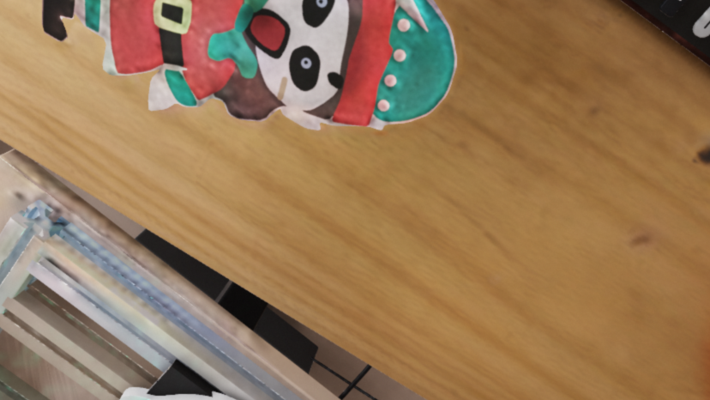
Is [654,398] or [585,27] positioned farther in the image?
[654,398]

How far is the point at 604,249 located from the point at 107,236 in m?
0.442

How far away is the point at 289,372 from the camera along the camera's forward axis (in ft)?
1.941

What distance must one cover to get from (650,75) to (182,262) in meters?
1.165

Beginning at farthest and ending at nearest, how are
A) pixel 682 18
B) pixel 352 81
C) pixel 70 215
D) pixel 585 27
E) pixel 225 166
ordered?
pixel 70 215 > pixel 225 166 > pixel 352 81 > pixel 585 27 > pixel 682 18

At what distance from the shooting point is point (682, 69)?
8.73 inches

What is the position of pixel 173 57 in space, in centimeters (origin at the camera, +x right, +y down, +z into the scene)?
(-7.2, -5.7, 25.5)

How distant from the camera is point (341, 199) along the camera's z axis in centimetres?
26.6

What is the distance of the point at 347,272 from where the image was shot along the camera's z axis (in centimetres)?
27.9

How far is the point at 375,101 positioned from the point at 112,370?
432 millimetres

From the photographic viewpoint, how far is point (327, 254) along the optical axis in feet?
0.911

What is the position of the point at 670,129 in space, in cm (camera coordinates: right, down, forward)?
(11.6, -2.6, 23.0)

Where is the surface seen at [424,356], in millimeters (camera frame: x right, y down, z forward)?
(32, 71, 290)

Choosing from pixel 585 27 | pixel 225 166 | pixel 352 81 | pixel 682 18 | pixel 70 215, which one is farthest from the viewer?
pixel 70 215

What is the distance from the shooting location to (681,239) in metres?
0.246

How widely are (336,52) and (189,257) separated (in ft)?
3.708

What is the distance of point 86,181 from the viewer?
0.286m

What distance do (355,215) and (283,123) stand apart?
4.9 cm

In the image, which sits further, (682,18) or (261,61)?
(261,61)

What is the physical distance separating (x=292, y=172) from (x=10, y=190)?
0.397 metres

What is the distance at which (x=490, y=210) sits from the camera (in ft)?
0.839

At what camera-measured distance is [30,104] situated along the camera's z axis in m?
0.276

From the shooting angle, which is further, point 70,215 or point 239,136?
point 70,215
